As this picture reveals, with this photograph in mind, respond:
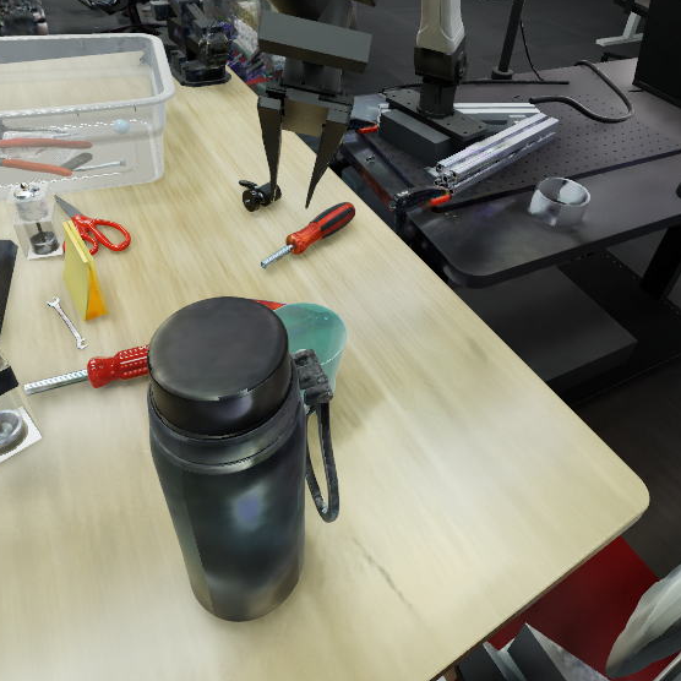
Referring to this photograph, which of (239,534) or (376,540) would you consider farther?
(376,540)

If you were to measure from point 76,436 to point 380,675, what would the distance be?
303 mm

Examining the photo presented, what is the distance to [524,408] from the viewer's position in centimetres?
54.1

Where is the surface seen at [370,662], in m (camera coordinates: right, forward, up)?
(0.022, 0.407, -0.202)

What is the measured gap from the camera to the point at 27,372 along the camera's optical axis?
1.799 ft

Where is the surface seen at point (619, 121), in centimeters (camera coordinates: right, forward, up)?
(60.1, 106.8, 47.2)

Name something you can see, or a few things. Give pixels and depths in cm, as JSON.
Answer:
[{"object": "small clear container", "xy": [34, 239], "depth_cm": 63.5}, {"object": "dark grey water bottle", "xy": [224, 516], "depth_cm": 30.8}, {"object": "red handled screwdriver", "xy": [127, 370], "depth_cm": 53.1}]

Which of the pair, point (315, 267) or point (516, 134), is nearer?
point (315, 267)

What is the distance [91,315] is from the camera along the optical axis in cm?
59.2

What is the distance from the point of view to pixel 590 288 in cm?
169.2

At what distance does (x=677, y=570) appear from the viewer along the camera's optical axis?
674mm

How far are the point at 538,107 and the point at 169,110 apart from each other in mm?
769

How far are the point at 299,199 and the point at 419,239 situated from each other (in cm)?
19.8

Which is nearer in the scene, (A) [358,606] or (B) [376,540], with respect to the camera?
(A) [358,606]

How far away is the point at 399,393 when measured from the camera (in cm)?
54.8

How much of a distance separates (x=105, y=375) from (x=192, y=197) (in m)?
0.323

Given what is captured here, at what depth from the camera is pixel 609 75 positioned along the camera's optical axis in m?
1.287

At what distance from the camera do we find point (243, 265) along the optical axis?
663mm
